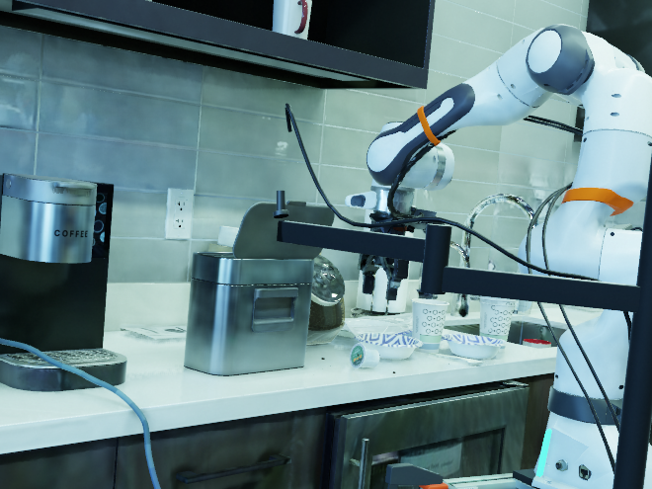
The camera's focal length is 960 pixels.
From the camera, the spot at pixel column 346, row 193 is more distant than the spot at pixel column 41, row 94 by 0.66 meters.
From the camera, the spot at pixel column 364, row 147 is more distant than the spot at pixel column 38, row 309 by 1.05 meters.
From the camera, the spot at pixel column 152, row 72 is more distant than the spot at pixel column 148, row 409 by 0.67 meters.
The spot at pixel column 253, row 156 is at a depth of 2.37 meters.
